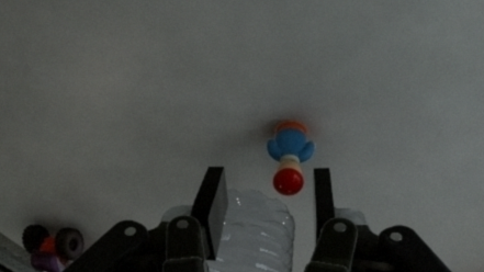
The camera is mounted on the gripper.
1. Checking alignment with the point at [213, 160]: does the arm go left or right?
Left
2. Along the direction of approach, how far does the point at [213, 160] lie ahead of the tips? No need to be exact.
1 inch
